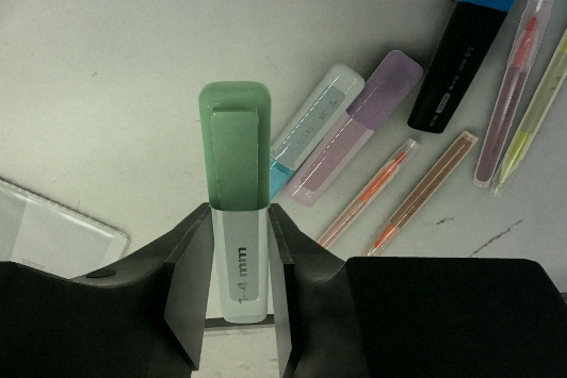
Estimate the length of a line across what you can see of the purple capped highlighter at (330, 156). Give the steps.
Real size ≈ 7.0 cm
Endpoints: (295, 202), (358, 122)
Size in the image = √((358 - 295)² + (202 - 122)²) = 102 px
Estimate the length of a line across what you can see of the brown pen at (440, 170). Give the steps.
Real size ≈ 8.2 cm
Endpoints: (394, 225), (472, 134)
Size in the image = √((472 - 394)² + (225 - 134)²) = 120 px
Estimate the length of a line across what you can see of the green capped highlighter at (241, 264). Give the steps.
Real size ≈ 2.2 cm
Endpoints: (216, 266), (268, 263)
Size in the image = √((268 - 216)² + (266 - 263)²) = 52 px
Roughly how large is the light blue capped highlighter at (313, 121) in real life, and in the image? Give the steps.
Real size ≈ 7.3 cm
Endpoints: (281, 163), (353, 70)
Size in the image = √((353 - 281)² + (163 - 70)²) = 118 px
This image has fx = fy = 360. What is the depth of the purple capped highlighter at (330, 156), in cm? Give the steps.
Depth = focal length · real size / size in the image = 360 · 7.0 / 102 = 24.7 cm
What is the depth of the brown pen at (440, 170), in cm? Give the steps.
Depth = focal length · real size / size in the image = 360 · 8.2 / 120 = 24.6 cm
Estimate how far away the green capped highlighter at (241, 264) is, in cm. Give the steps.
Depth = focal length · real size / size in the image = 360 · 2.2 / 52 = 15.2 cm
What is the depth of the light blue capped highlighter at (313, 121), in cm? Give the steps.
Depth = focal length · real size / size in the image = 360 · 7.3 / 118 = 22.3 cm
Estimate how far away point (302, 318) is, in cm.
7.3
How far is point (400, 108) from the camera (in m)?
0.24
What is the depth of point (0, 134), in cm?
25.7
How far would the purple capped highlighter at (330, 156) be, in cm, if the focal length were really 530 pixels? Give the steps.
Depth = focal length · real size / size in the image = 530 · 7.0 / 102 = 36.4 cm
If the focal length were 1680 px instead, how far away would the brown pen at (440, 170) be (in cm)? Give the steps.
Depth = focal length · real size / size in the image = 1680 · 8.2 / 120 = 114.8 cm
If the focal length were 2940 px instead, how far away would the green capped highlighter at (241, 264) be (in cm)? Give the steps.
Depth = focal length · real size / size in the image = 2940 · 2.2 / 52 = 124.4 cm
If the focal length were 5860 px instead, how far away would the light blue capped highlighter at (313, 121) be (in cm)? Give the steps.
Depth = focal length · real size / size in the image = 5860 · 7.3 / 118 = 362.5 cm
